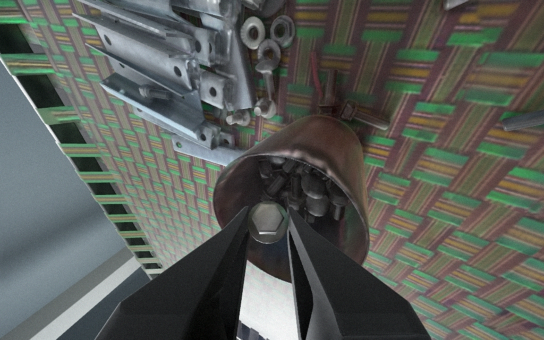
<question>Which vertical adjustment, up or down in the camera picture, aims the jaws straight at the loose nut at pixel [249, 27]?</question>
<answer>up</answer>
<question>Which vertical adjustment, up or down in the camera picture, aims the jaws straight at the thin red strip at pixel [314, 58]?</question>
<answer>up</answer>
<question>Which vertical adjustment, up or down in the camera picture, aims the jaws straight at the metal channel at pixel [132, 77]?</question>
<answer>up</answer>
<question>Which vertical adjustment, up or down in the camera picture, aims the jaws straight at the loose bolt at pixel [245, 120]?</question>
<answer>up</answer>
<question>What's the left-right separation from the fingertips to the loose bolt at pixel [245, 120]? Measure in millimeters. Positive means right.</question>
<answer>-33</answer>
